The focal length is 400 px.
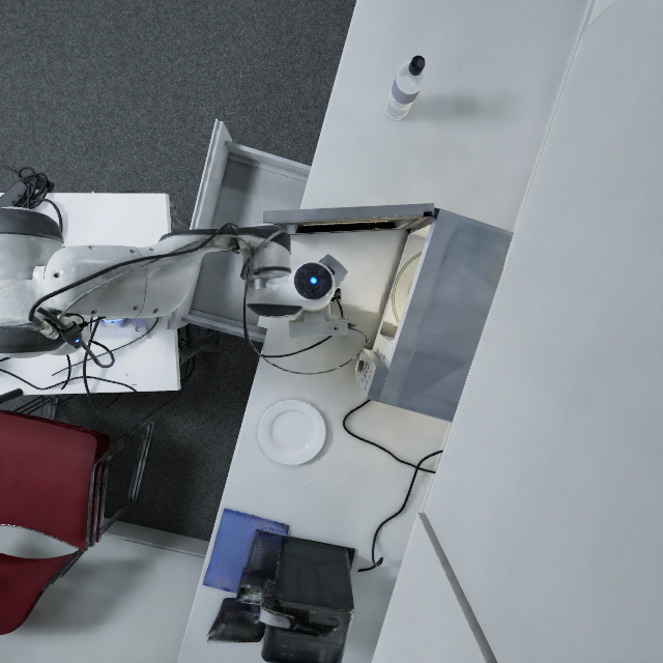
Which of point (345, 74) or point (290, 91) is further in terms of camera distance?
point (290, 91)

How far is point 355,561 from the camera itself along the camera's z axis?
47.87 inches

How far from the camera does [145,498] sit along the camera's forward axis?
2090mm

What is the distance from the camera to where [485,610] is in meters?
0.338

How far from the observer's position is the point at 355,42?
3.387 ft

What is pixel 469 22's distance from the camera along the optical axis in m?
1.040

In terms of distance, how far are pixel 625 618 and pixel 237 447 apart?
3.405 ft

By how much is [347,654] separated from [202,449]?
3.787 feet

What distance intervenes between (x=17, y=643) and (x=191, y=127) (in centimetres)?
212.3

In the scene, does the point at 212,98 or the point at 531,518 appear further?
the point at 212,98

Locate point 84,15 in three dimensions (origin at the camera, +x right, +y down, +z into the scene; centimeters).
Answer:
(-109.4, -140.1, 179.3)

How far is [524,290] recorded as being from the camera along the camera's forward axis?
0.419 m

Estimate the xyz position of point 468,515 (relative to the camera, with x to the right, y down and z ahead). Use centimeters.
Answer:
(13.7, 18.4, 40.4)

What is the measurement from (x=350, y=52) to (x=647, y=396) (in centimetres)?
110.0

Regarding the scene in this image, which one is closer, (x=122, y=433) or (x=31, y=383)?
(x=31, y=383)

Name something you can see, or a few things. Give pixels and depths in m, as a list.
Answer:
- black coffee machine (322, 601): 0.978 m
- white plate (296, 421): 1.146 m
- blue mat (239, 551): 1.186 m
- water bottle (407, 90): 0.895 m

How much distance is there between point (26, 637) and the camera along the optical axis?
1428 millimetres

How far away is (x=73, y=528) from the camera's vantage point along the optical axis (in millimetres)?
1544
